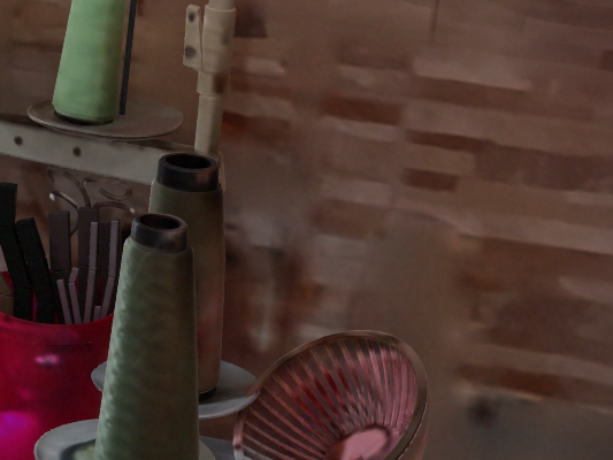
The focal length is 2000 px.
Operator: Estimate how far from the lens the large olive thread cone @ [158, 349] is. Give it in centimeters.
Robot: 128 cm
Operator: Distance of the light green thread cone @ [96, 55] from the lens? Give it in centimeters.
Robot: 148 cm
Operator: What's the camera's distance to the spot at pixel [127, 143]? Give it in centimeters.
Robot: 150 cm
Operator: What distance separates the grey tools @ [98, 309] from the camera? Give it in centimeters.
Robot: 150 cm
